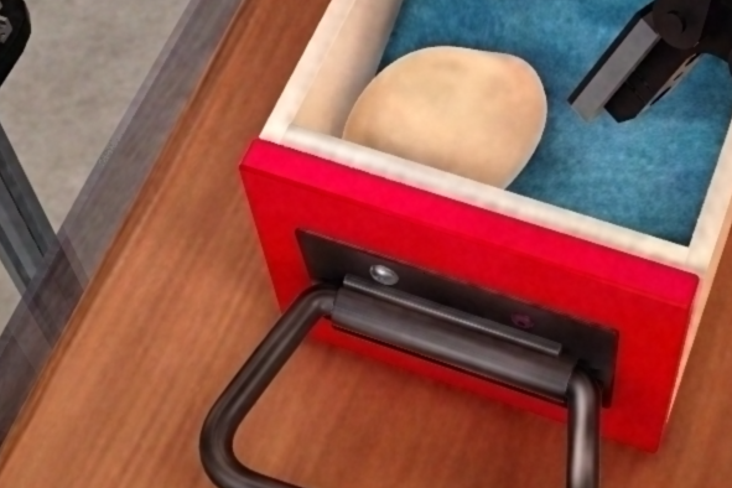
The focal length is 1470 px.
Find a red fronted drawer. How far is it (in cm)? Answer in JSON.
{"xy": [344, 276], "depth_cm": 37.3}
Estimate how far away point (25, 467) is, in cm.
40.2
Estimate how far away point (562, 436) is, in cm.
40.5
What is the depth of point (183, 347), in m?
0.420
